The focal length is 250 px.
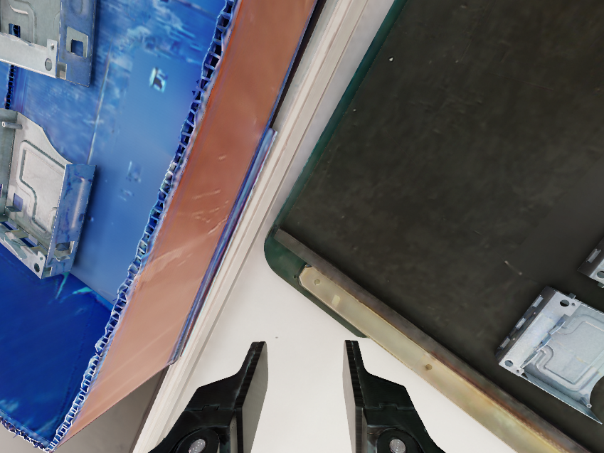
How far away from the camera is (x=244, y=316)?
1.689 ft

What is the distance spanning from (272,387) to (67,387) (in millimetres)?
395

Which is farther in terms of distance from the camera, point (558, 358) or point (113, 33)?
point (558, 358)

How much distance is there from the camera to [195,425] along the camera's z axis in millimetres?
69

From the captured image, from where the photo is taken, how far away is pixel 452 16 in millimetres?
289

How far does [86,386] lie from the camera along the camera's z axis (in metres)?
0.14

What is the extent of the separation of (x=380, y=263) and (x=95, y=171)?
336mm

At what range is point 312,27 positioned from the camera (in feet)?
0.53

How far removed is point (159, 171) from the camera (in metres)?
0.21

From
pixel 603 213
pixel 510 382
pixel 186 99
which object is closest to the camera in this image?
pixel 186 99

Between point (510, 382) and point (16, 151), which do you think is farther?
point (510, 382)

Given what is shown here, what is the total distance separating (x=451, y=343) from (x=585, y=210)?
0.22m

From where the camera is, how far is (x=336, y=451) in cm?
47.0

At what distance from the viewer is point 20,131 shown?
0.836 feet

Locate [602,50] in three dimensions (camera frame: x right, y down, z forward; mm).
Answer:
(313, -183, 241)

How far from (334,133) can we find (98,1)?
0.26 m

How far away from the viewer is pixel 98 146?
0.23m

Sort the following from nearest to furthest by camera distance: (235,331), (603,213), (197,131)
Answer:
1. (197,131)
2. (603,213)
3. (235,331)

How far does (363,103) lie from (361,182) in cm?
10.7

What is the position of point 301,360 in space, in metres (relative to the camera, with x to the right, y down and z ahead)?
(0.002, 0.252, 0.475)

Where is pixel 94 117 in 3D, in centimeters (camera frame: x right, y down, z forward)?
(-17.2, -9.1, 22.3)

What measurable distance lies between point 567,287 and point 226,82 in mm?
403

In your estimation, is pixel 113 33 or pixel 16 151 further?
pixel 16 151
